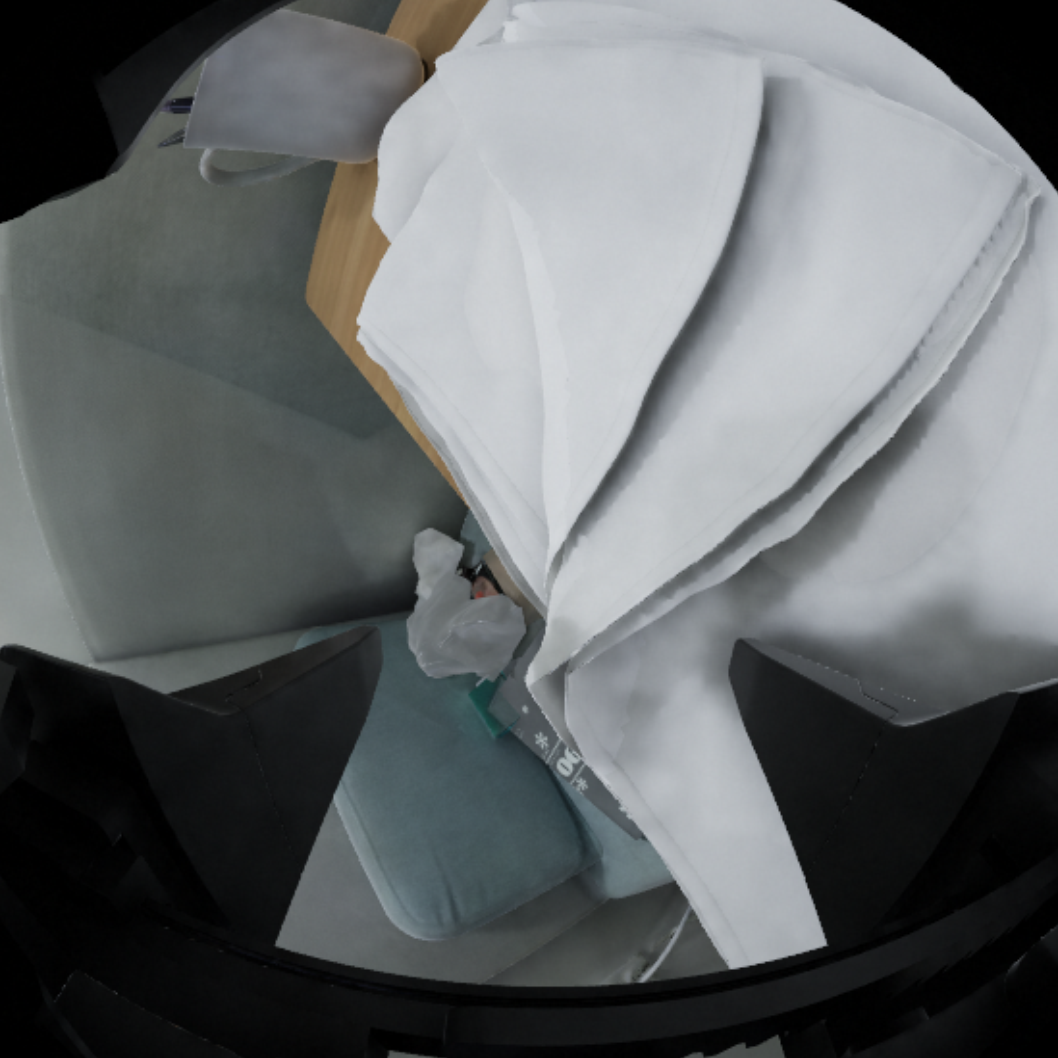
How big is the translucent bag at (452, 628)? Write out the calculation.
Real size ≈ 13.8 cm
Edges: (417, 609), (510, 659)
Size in pixels = √((510 - 417)² + (659 - 609)²) = 106 px
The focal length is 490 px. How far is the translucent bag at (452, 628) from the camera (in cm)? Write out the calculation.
Depth = focal length × real size / size in pixels = 490 × 13.8 / 106 = 63.8 cm
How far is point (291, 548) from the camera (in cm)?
66.2
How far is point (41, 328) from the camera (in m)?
0.266
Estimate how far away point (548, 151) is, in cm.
10.3
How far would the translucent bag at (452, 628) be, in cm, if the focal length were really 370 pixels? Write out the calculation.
Depth = focal length × real size / size in pixels = 370 × 13.8 / 106 = 48.2 cm
